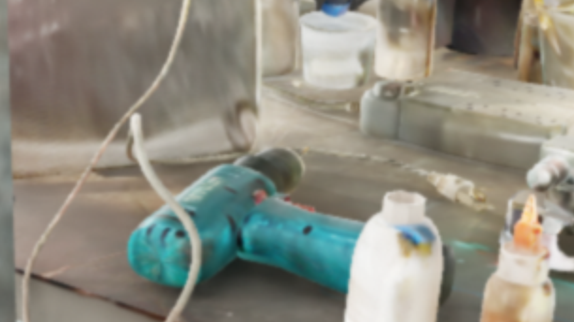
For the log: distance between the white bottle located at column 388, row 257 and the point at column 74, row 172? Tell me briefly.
Looks like 371 mm.
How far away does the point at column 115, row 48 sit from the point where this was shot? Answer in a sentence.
The point at column 115, row 48 sits about 1136 mm away.
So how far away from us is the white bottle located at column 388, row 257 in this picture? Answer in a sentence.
The depth is 846 mm.
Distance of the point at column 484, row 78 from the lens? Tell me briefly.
Somewhere near 1306 mm.
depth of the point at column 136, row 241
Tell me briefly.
Depth: 954 mm.
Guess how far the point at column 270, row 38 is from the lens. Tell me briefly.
Somewhere near 1387 mm.
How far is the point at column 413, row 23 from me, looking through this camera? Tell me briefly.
Looks like 1379 mm.
